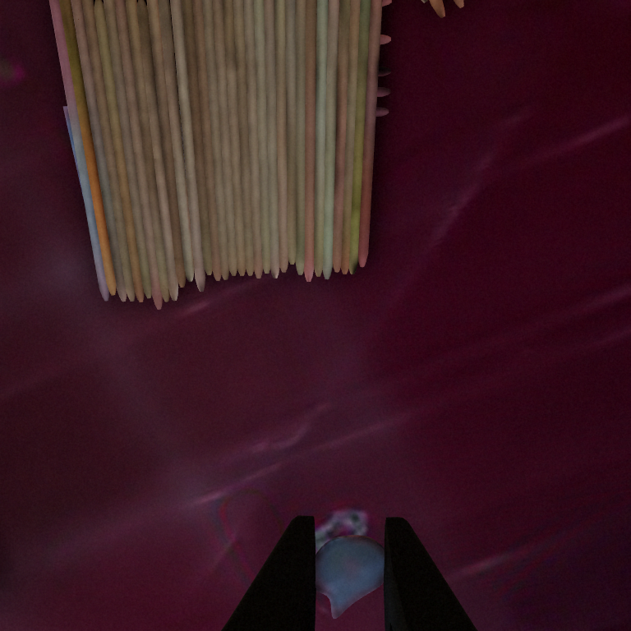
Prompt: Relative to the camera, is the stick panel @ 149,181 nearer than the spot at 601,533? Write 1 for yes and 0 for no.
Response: 1

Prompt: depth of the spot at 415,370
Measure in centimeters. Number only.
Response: 14.6

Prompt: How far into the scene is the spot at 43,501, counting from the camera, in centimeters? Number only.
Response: 15.8

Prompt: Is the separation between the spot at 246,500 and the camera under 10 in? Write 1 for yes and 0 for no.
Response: 1

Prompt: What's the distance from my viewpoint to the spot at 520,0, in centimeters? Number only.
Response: 12.6

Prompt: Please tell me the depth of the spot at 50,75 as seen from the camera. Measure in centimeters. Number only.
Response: 13.2

